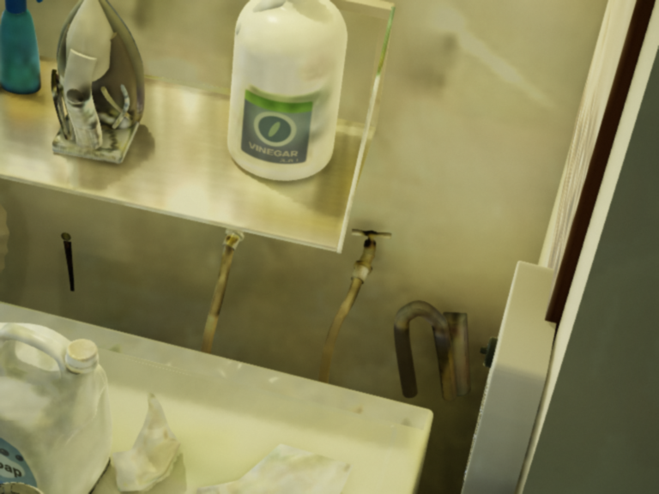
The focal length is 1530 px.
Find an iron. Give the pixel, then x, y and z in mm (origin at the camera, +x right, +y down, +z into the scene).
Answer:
(91, 104), at (-314, -189, 2021)

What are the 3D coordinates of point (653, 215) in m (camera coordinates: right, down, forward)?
(0.236, -0.023, 1.115)

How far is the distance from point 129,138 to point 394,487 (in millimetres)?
600

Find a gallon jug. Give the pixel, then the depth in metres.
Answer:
(295,38), 1.962 metres

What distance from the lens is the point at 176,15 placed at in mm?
2181

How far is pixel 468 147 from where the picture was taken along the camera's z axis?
2.215 metres

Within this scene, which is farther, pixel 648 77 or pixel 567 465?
pixel 567 465

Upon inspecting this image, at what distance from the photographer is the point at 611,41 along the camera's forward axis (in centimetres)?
140.0

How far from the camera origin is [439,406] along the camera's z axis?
2542 mm

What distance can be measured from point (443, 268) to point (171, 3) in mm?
583

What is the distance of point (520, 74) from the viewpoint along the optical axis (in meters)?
2.123

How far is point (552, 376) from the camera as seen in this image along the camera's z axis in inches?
51.46

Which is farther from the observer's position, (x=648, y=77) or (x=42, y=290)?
(x=42, y=290)

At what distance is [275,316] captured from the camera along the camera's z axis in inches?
98.21

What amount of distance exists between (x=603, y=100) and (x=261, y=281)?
4.047ft

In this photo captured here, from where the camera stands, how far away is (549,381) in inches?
52.30

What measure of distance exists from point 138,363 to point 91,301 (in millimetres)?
388

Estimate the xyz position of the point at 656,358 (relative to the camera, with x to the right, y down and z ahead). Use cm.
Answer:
(25.7, 8.8, 120.0)

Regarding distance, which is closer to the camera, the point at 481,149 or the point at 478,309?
the point at 481,149
